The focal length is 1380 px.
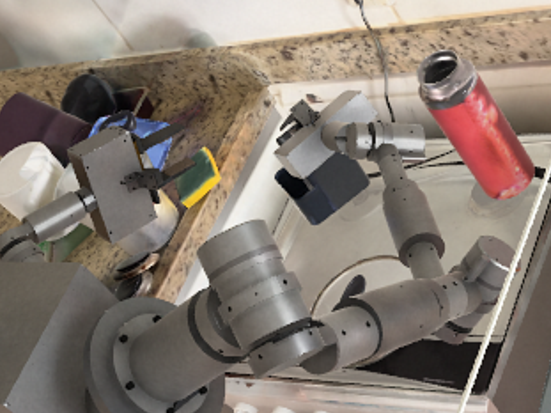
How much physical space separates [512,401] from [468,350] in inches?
3.90

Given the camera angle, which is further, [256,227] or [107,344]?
[107,344]

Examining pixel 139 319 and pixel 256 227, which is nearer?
pixel 256 227

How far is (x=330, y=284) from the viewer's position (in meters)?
2.165

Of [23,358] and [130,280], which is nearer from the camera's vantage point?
[23,358]

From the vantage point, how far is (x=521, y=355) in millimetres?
1978

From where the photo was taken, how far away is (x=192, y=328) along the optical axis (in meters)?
1.339

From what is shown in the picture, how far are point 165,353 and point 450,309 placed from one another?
13.00 inches

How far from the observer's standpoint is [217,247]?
129.5cm

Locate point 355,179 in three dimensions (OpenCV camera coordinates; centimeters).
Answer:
(12.8, -4.3, 220.6)

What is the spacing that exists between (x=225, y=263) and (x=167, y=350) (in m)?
0.132

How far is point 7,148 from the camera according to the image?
2.547 m

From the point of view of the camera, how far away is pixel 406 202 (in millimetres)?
1738

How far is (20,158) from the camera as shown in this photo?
242.2 centimetres

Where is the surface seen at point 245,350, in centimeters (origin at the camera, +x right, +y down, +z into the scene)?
(-2.9, 13.7, 131.3)

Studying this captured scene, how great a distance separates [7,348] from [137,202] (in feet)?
1.937

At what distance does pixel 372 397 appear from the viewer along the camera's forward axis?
2.008m

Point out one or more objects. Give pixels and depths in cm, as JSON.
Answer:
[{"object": "red open thermos", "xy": [447, 100], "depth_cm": 194.4}]
